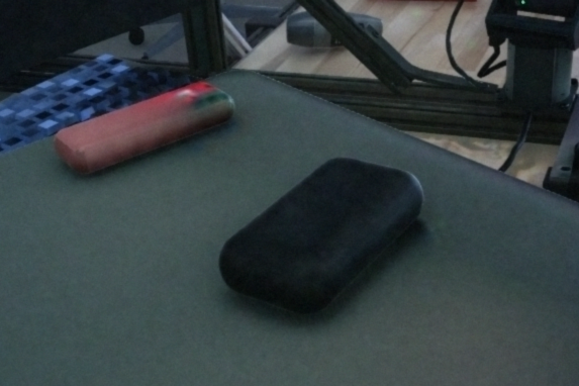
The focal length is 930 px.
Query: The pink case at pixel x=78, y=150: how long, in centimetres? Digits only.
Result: 11.9
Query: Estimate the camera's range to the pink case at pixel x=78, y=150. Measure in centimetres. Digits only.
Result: 56.9
